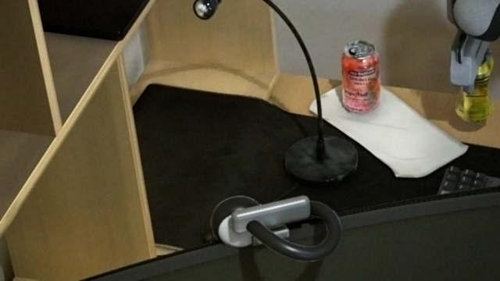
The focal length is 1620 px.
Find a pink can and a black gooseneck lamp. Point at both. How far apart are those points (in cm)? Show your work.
Pink can: pixel (353, 56), depth ≈ 275.2 cm
Black gooseneck lamp: pixel (321, 157), depth ≈ 268.5 cm
Difference in the image plane ≈ 18.0 cm
Depth difference = 275.2 - 268.5 = 6.7 cm
Straight-line distance = √(difference in the image plane² + depth difference²) = √(18.0² + 6.7²) = 19.2 cm
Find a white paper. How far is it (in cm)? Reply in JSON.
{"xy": [392, 143], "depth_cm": 273.9}
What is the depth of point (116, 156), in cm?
230.1
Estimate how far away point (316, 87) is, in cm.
260.4
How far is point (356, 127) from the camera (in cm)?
278.2
